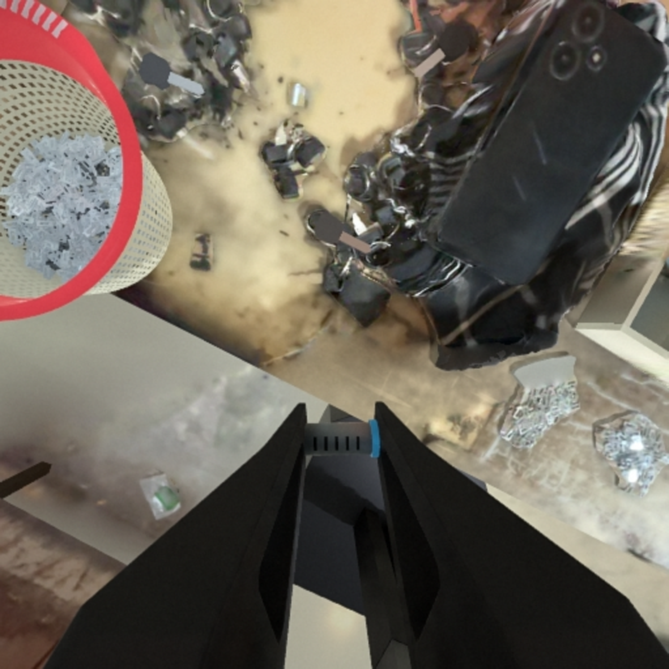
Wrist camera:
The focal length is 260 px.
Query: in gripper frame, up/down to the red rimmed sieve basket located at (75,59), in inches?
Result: up: 5.5
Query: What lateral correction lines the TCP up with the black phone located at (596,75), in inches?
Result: right: 6.4
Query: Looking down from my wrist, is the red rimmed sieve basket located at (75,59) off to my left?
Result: yep
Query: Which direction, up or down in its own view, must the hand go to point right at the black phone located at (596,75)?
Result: up
